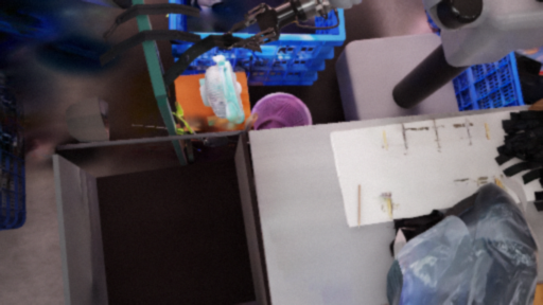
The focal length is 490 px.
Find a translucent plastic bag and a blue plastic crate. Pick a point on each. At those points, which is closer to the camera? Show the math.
Translucent plastic bag: at (476, 266), depth ≈ 141.9 cm
Blue plastic crate: at (518, 94), depth ≈ 185.6 cm
Compare the depths: 141.9 < 185.6
Closer to the camera: translucent plastic bag
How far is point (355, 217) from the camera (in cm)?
154.0
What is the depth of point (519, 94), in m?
1.854
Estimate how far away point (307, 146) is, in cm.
157.1
